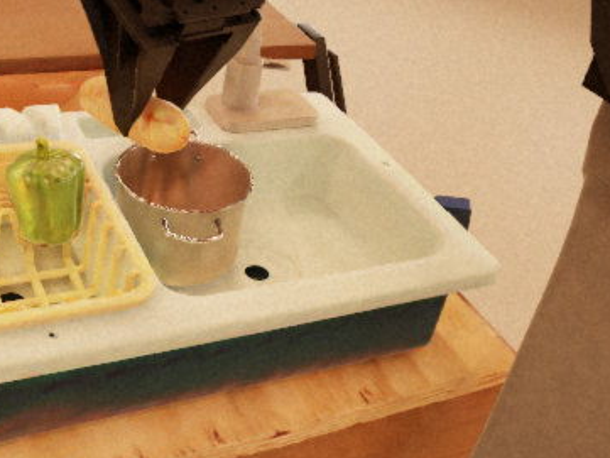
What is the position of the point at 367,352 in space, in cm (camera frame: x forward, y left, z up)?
(63.2, -4.1, -8.2)

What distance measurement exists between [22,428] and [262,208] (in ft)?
0.904

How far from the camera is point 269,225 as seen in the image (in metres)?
0.716

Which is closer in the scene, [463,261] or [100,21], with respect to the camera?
[100,21]

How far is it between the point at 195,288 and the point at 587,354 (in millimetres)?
393

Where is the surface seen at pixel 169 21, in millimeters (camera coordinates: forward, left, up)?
(442, 67, 102)

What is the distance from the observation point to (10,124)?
63.4 cm

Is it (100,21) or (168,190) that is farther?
(168,190)

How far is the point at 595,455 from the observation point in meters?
0.283

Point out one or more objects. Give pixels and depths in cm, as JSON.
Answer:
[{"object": "orange brown bread roll", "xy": [154, 134], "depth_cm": 48.6}]

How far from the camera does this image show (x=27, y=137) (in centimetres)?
64.2

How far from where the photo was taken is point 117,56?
47.4 cm

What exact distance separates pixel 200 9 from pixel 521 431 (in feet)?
0.829

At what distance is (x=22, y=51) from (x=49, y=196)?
0.848 ft

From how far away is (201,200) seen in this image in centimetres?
69.4

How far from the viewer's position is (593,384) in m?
0.278

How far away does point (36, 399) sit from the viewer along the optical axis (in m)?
0.517
